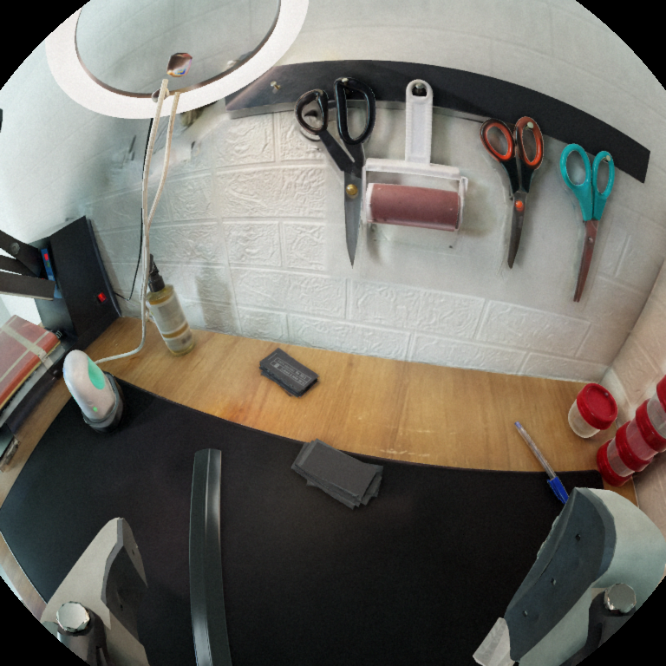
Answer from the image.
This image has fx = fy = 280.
> What is the depth value of the grey ruler at (209, 622)?
approx. 15.6 centimetres
> How far away from the viewer does the grey rectangular sheet at (340, 474) sit?
approx. 29.0 centimetres
> the depth at the yellow pump bottle at (168, 326)?
approx. 42.2 centimetres
> Work out which of the black tailor scissors at (349, 192) and the spot at pixel (391, 288) is closer to the camera.
the black tailor scissors at (349, 192)
> what depth is the lint roller at (418, 117) at
approx. 22.3 centimetres
> I wonder if the spot at pixel (25, 331) is further away from the camera than the spot at pixel (225, 33).
yes
> I need to know which of the spot at pixel (54, 322) and the spot at pixel (434, 114) is farther from the camera.
the spot at pixel (54, 322)
> Would the spot at pixel (508, 112) be farther from the viewpoint than the spot at pixel (197, 328)?
no
